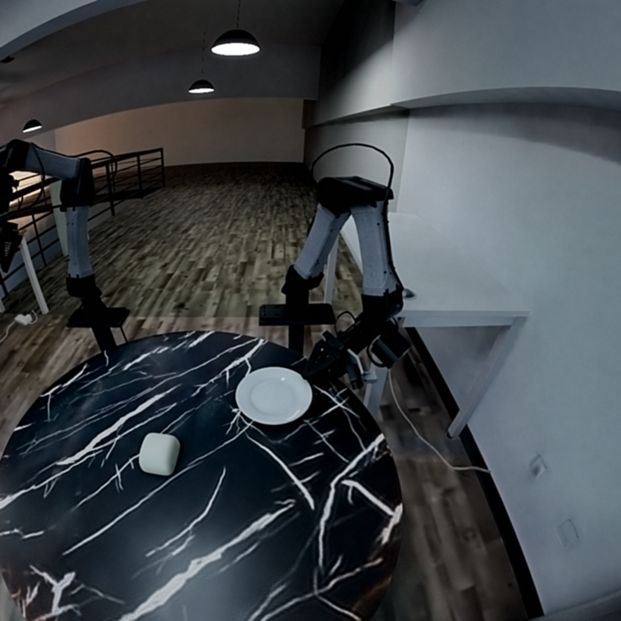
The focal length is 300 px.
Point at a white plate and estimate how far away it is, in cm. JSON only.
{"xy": [287, 400], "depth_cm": 59.1}
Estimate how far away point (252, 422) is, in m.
0.543
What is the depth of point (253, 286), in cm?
248.2
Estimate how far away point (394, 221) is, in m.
1.654
